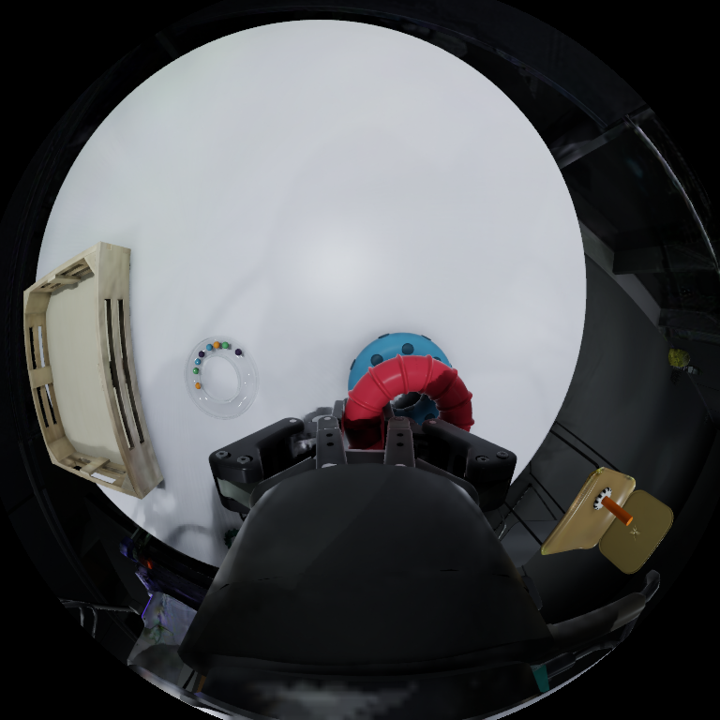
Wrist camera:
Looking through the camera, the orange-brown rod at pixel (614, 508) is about 55 cm away.
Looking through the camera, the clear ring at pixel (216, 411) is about 23 cm away.
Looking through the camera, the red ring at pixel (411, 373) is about 17 cm away.
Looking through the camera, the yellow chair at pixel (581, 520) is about 67 cm away.
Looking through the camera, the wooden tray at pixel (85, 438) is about 25 cm away.
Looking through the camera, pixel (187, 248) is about 22 cm away.
